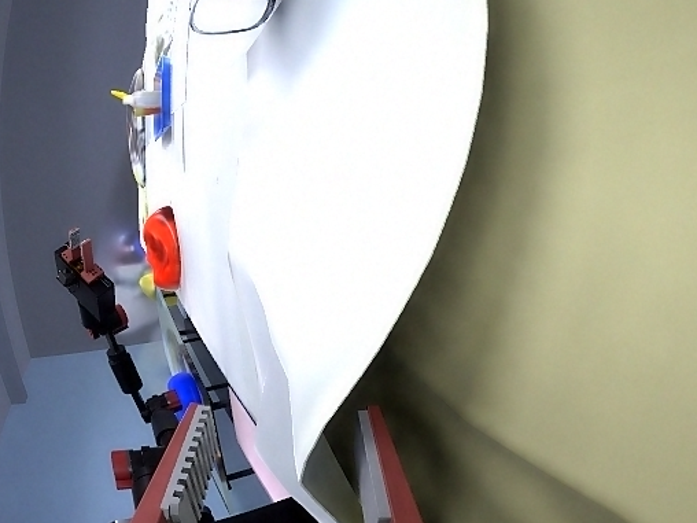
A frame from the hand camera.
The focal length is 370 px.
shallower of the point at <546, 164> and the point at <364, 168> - The point at <546, 164>.
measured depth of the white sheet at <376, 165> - 14.5 centimeters.
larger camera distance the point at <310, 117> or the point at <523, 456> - The point at <310, 117>.
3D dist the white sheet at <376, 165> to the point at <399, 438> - 14.5 centimeters.
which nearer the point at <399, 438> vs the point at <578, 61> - The point at <578, 61>.
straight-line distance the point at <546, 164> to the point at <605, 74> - 3.6 centimeters.
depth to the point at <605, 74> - 8.4 centimeters.
